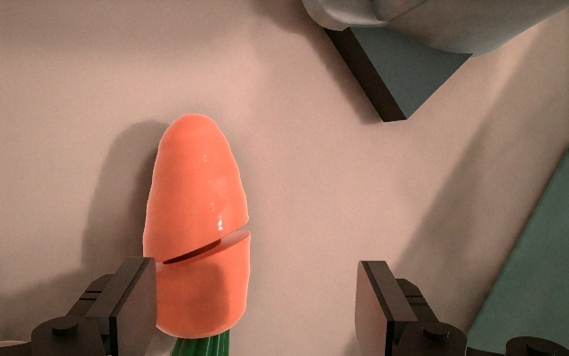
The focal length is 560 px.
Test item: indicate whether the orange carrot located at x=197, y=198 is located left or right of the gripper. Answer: I'd say left.
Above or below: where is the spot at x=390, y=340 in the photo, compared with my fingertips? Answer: The spot at x=390, y=340 appears below the fingertips in the photo.
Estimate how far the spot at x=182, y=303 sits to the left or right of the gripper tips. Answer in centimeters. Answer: From here, 2.4 centimeters to the left.
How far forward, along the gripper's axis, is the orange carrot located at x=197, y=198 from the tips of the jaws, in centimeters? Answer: It's 3.3 centimeters.
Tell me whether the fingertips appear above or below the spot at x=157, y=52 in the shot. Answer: In the shot, the fingertips are below the spot at x=157, y=52.
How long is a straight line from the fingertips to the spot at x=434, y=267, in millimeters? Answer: 146 millimeters away.
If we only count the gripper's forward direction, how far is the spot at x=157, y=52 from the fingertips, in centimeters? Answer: That'd be 7.5 centimeters.
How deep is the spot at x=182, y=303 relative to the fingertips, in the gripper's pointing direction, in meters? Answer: The spot at x=182, y=303: 0.023 meters.
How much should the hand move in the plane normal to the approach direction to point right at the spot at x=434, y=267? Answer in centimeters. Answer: Move the gripper 8.3 centimeters to the right and 4.0 centimeters down.
